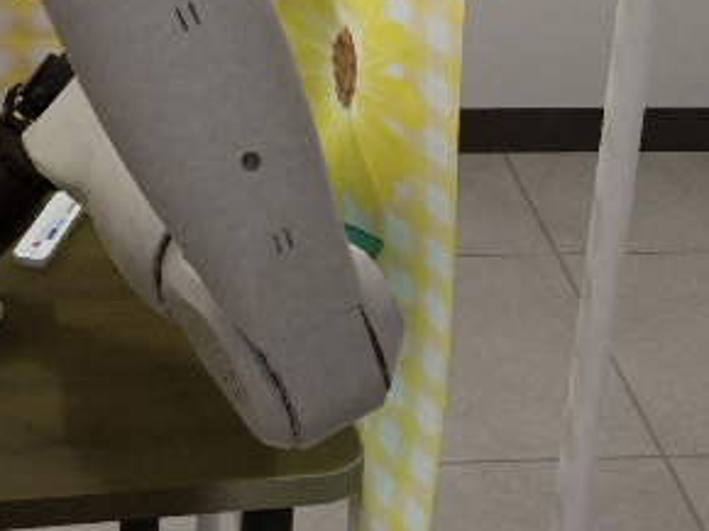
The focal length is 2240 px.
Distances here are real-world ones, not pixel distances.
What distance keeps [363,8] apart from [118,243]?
0.232m

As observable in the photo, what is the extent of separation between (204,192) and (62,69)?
0.493 metres

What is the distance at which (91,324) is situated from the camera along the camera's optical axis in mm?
1779

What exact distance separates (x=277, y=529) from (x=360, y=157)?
0.311m

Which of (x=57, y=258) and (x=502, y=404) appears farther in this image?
(x=502, y=404)

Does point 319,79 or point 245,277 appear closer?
point 245,277

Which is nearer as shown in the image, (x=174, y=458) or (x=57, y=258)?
(x=174, y=458)

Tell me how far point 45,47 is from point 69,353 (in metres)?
0.397

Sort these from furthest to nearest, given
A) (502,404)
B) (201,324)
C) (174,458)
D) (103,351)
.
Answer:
(502,404)
(103,351)
(174,458)
(201,324)

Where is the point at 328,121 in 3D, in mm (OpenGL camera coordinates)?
(-18, 100, -1557)

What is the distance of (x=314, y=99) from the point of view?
1572 millimetres

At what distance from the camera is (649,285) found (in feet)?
11.556

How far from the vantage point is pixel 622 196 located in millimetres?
1432

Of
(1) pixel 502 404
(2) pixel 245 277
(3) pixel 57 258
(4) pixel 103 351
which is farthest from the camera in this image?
(1) pixel 502 404

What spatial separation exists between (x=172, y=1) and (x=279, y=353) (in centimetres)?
21.2

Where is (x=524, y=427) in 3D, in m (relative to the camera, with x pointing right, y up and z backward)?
(0.235, -0.223, -3.117)

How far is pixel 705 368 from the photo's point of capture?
3.299m

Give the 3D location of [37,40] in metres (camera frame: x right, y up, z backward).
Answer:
(-0.286, 0.203, -2.019)

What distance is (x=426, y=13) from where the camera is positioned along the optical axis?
1420 mm

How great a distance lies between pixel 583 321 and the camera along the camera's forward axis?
1.478m

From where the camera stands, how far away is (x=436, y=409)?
1.523 m

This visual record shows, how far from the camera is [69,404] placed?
1668 mm

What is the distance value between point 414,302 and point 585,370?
0.410 feet
